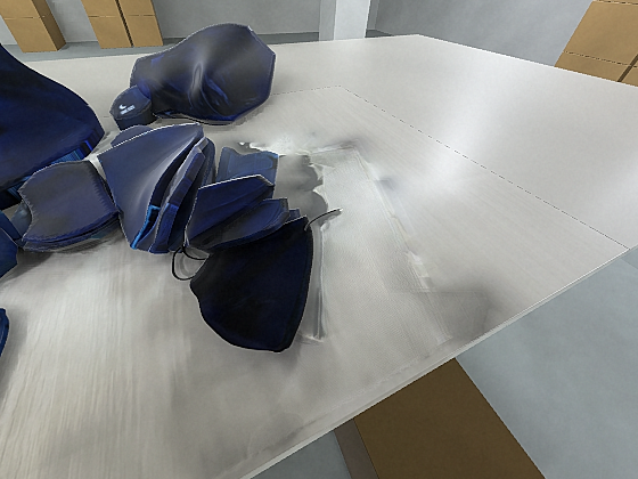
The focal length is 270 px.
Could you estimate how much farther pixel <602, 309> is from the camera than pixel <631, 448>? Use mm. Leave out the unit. 327
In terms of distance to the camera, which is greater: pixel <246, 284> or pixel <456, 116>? pixel <456, 116>
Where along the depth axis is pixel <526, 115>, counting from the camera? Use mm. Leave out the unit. 628
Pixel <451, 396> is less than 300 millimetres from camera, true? nope
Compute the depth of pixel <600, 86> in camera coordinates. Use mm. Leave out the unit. 822
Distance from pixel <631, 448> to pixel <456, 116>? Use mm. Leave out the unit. 1074
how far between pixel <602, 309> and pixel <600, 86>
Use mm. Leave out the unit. 873
